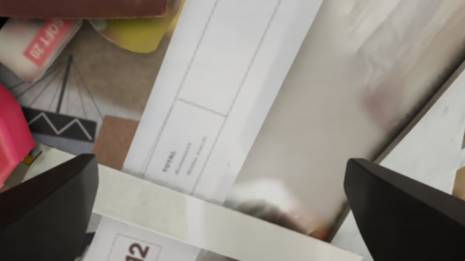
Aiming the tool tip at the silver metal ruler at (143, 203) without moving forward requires 3.1 cm left and 4.1 cm down.
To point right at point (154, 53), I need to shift 2.4 cm left and 2.5 cm up.
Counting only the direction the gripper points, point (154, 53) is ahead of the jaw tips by 4.8 cm.
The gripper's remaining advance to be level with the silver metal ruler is 4.6 cm.
